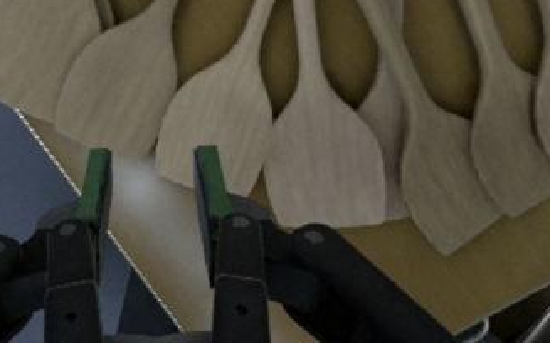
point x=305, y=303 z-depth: 12.7 centimeters
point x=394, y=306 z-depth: 10.8 centimeters
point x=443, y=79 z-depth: 34.8 centimeters
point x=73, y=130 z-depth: 27.1 centimeters
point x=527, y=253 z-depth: 40.6 centimeters
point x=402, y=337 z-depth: 10.3 centimeters
